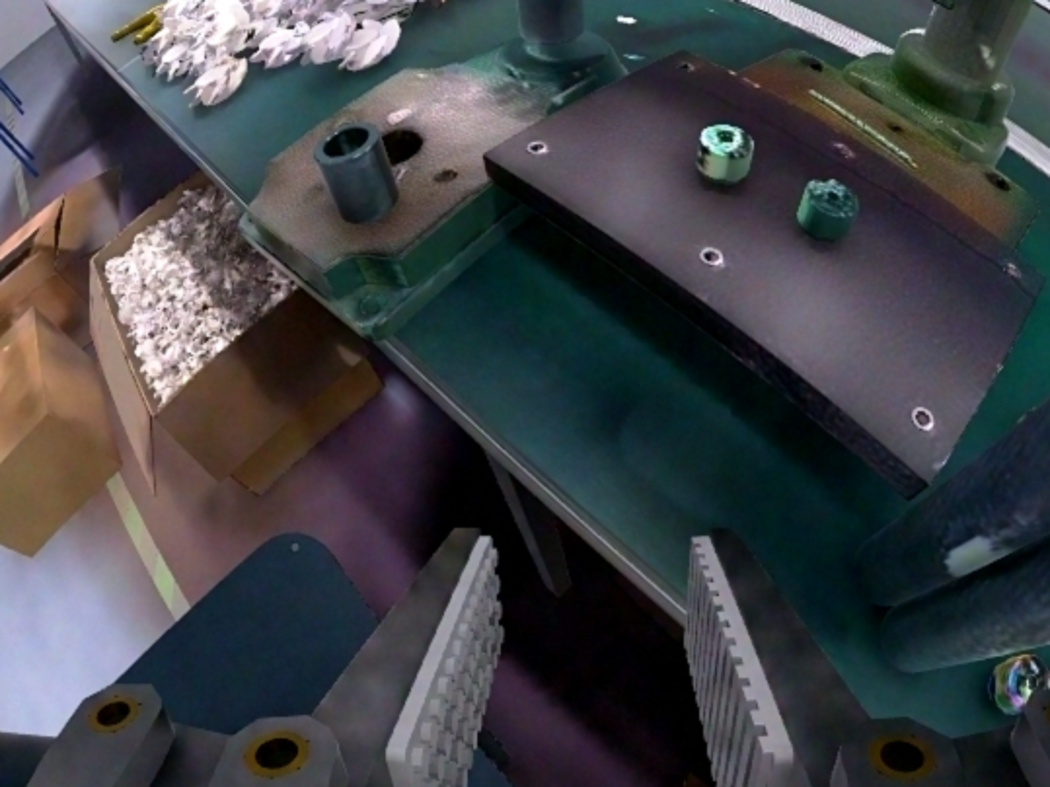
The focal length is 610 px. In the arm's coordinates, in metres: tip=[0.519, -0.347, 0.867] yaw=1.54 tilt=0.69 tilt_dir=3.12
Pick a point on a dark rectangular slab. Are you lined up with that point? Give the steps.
Dark rectangular slab: at (618, 166)
Where the gripper would land if lowered vertically: (602, 692)
Gap right in the picture ≈ 0.007 m
Gap up in the picture ≈ 0.158 m
Picture right, in the arm's axes = (cos(yaw), sin(yaw)) = (cos(1.54), sin(1.54)) = (0.031, 1.000)
Picture up, in the arm's axes = (-sin(yaw), cos(yaw)) = (-1.000, 0.031)
Move = gap right × picture right + gap up × picture up = 0.007 × (0.031, 1.000) + 0.158 × (-1.000, 0.031) = (-0.158, 0.012) m
Target = tip + move = (0.519, -0.347) + (-0.158, 0.012) = (0.361, -0.335) m
Length of the move = √((-0.158)² + 0.012²) = 0.158 m
Lined up (within 0.02 m)? 0.158 ≥ 0.02, so no
